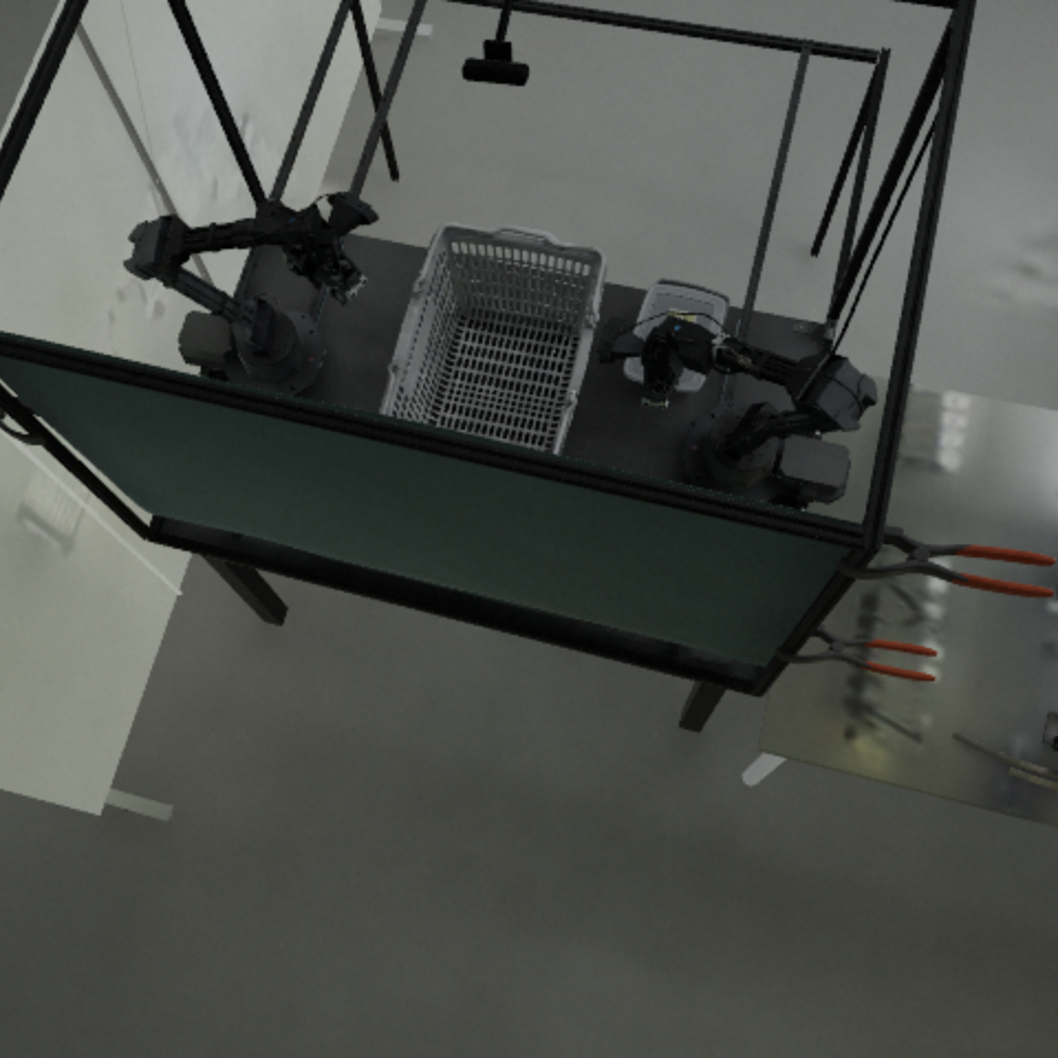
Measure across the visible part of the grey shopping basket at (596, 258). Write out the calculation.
True size: about 34.1 cm
Edge pixels: (408, 308), (588, 353)
Size in pixels = sqrt((588 - 408)^2 + (353 - 308)^2) = 186 px
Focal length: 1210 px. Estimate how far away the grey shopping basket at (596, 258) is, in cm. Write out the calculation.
Distance = focal length * true size / size in pixels = 1210 * 34.1 / 186 = 221.8 cm
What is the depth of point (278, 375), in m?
2.413
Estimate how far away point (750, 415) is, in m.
2.154
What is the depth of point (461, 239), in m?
2.265
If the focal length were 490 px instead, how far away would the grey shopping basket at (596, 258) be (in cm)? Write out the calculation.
Distance = focal length * true size / size in pixels = 490 * 34.1 / 186 = 89.8 cm
